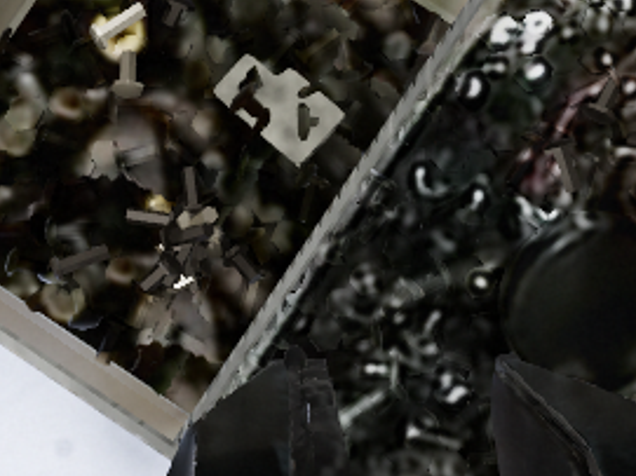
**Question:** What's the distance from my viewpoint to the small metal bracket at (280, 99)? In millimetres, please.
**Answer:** Roughly 134 mm.

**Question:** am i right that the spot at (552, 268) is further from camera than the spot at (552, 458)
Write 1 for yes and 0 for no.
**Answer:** 1

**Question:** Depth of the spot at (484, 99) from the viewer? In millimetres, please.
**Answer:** Roughly 135 mm.

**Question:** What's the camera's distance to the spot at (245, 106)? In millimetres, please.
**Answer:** Roughly 133 mm.

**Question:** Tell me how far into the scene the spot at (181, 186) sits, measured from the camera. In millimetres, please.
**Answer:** Roughly 137 mm.

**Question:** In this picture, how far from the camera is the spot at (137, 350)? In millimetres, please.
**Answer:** Roughly 134 mm.

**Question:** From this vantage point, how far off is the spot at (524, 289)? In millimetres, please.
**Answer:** Roughly 129 mm.

